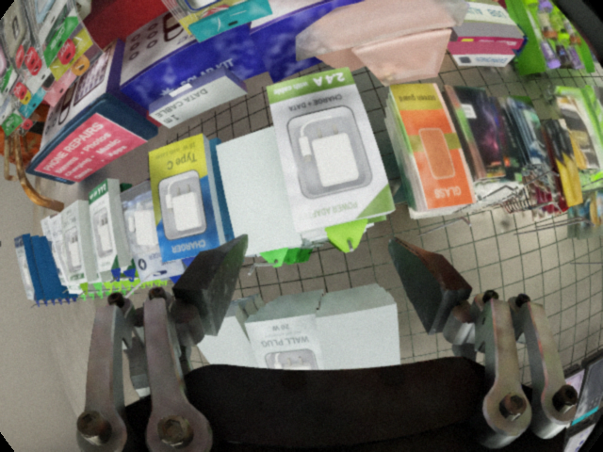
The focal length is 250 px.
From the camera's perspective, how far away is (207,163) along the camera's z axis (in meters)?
0.314

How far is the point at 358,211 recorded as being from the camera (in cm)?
21.7

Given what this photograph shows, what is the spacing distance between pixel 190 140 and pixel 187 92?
13.2 cm

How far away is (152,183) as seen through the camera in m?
0.309

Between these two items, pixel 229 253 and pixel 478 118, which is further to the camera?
pixel 478 118

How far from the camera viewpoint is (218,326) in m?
0.080

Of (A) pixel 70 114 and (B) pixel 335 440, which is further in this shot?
(A) pixel 70 114

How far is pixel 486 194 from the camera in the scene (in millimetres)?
292

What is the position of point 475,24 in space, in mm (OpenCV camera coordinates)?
(333, -386, 288)

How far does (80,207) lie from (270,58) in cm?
44.7

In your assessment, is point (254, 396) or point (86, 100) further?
point (86, 100)

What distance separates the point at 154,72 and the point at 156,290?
1.384 feet

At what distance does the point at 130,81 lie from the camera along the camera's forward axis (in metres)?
0.308

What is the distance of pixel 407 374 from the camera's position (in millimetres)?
40

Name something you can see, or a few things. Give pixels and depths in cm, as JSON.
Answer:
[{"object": "pink wrapped pouch", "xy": [361, 31], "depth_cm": 24.4}, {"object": "charger box", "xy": [101, 207], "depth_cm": 36.0}, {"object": "orange pack", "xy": [424, 180], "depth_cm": 26.4}]

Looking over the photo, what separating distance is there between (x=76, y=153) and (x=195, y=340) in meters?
0.565

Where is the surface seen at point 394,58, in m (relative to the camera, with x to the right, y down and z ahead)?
(0.115, -0.208, 0.250)

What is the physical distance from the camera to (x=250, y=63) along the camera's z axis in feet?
1.212
